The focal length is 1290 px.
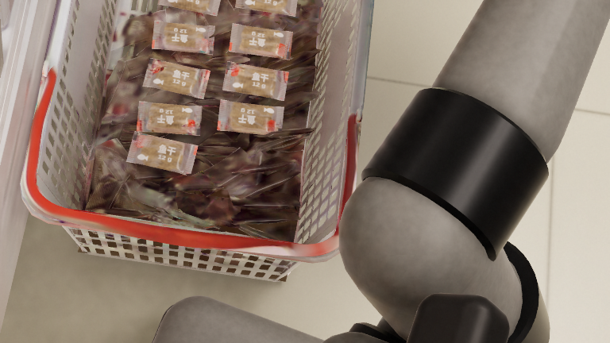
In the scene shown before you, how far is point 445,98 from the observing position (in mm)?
696

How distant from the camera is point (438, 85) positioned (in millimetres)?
719

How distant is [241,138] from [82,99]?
18.8 centimetres

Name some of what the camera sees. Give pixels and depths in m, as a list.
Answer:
- brown snack (250,118): 1.454 m

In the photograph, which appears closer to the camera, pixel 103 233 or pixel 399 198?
pixel 399 198

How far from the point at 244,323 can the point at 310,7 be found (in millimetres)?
479

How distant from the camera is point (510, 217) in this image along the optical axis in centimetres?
69.2

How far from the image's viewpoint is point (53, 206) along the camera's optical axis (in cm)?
125.0

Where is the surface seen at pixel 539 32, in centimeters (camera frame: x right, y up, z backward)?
(12.9, 7.6, -70.8)

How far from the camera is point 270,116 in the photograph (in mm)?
1458

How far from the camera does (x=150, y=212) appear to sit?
4.654 feet

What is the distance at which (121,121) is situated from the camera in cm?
149.1

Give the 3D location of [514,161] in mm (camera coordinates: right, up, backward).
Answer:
(111, 5, -685)

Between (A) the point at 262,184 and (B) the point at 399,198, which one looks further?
(A) the point at 262,184

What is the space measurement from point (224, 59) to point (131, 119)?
0.441 ft

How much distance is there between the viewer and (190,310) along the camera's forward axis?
4.183 feet

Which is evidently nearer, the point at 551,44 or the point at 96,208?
the point at 551,44

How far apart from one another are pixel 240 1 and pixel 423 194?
90.2 centimetres
